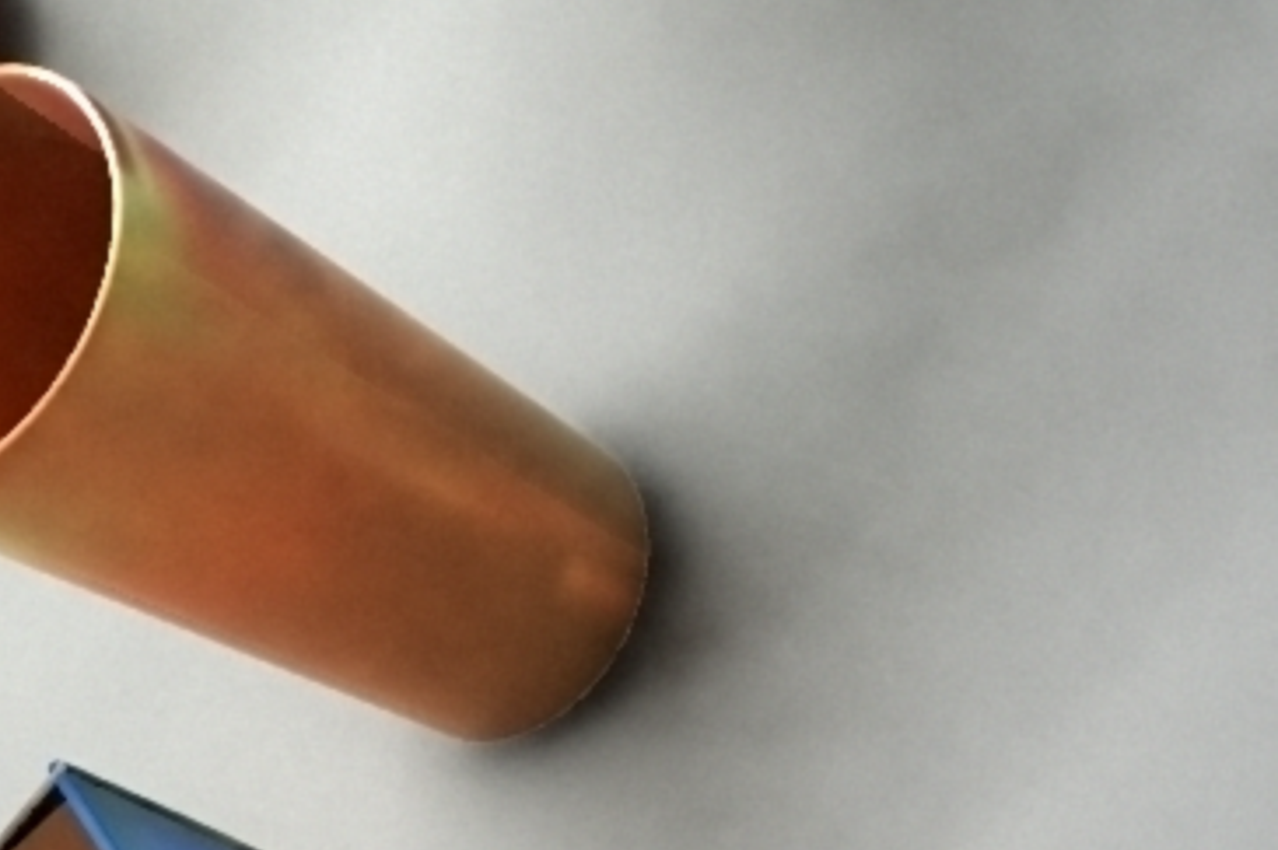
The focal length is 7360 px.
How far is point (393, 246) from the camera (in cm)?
98.3
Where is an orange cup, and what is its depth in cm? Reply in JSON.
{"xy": [449, 585], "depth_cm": 89.9}
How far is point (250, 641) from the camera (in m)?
0.900
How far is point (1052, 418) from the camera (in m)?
0.889
